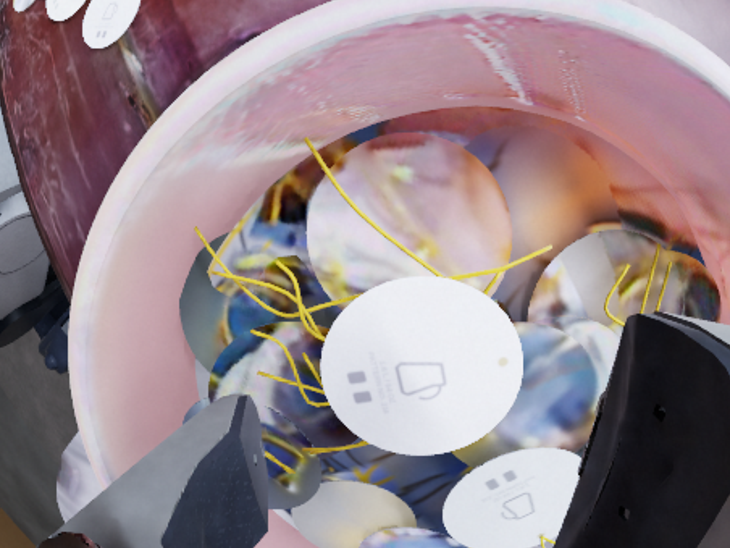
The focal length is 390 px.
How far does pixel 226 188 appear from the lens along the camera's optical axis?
3.75 inches

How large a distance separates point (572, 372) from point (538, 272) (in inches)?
1.21

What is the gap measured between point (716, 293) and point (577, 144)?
0.07 m

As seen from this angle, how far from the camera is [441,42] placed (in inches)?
2.50

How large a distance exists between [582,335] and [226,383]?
105 millimetres

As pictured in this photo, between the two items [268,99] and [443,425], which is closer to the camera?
[268,99]

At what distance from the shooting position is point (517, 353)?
9.1 cm

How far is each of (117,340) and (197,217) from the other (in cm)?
3.8

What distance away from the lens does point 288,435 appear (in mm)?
113

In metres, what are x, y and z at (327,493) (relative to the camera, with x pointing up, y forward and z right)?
(-0.084, 0.134, -0.017)

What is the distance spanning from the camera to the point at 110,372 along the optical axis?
0.09 meters

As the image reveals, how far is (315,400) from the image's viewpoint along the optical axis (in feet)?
0.37

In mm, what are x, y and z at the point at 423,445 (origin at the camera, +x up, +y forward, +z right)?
(-48, 100, 16)

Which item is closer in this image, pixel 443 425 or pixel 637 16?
pixel 637 16

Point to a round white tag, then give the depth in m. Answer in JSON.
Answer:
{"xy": [401, 346], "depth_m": 0.094}

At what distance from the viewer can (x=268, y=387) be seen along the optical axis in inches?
4.33

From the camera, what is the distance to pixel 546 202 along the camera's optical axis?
0.315 ft

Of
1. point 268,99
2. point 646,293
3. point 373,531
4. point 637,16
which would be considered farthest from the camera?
point 373,531
